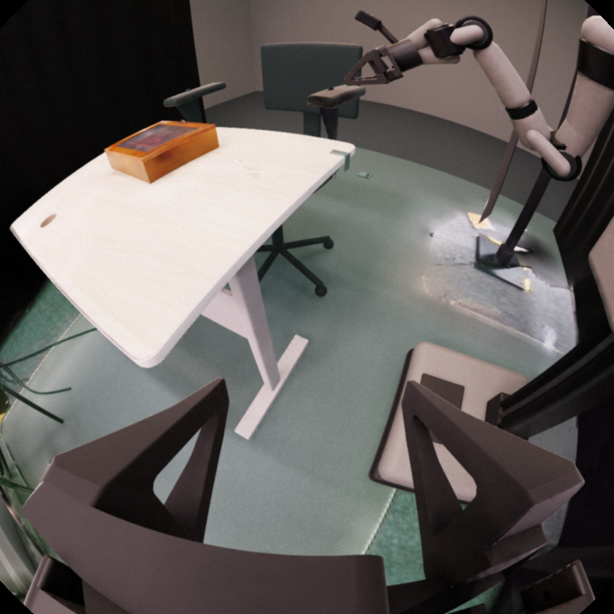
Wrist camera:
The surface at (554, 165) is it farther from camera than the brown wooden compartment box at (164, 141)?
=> no
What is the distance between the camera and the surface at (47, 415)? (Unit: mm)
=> roughly 768 mm
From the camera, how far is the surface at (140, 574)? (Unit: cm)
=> roughly 2.5 cm
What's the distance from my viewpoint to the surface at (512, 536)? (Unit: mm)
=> roughly 40 mm
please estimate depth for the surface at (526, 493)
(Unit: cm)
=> roughly 3.5 cm
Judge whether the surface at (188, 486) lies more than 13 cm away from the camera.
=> no
